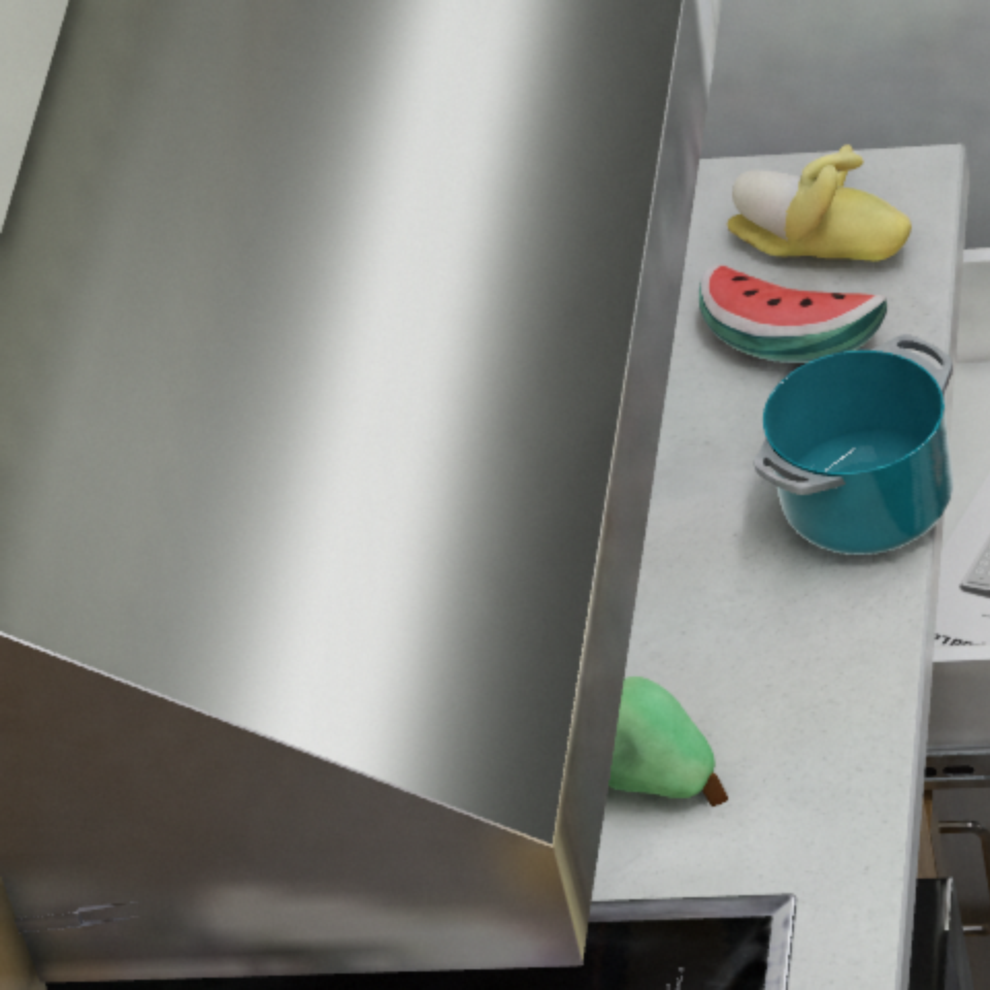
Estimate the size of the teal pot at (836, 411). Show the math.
Real size ≈ 13.2 cm
Edge pixels: (852, 350), (852, 554)
Size in the image = 554 - 350 = 204 px
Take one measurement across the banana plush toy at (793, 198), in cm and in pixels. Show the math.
Real size ≈ 10.8 cm
Edge pixels: (732, 195), (890, 204)
Size in the image = √((890 - 732)² + (204 - 195)²) = 158 px
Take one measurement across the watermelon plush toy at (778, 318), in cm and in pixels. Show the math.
Real size ≈ 12.0 cm
Edge pixels: (699, 303), (872, 336)
Size in the image = √((872 - 699)² + (336 - 303)²) = 176 px
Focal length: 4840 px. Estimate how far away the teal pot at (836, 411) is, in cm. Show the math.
Depth = focal length · real size / size in the image = 4840 · 13.2 / 204 = 313.2 cm
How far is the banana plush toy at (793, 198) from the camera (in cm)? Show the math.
Depth = focal length · real size / size in the image = 4840 · 10.8 / 158 = 330.8 cm
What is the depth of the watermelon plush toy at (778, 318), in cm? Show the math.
Depth = focal length · real size / size in the image = 4840 · 12.0 / 176 = 330.0 cm
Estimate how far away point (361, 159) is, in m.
2.224
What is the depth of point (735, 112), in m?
3.386
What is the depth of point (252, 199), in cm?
217.4
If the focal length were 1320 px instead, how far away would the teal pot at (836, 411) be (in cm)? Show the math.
Depth = focal length · real size / size in the image = 1320 · 13.2 / 204 = 85.4 cm
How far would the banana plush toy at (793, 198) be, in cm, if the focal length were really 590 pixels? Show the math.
Depth = focal length · real size / size in the image = 590 · 10.8 / 158 = 40.3 cm
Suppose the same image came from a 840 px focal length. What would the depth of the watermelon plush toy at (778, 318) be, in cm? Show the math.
Depth = focal length · real size / size in the image = 840 · 12.0 / 176 = 57.3 cm
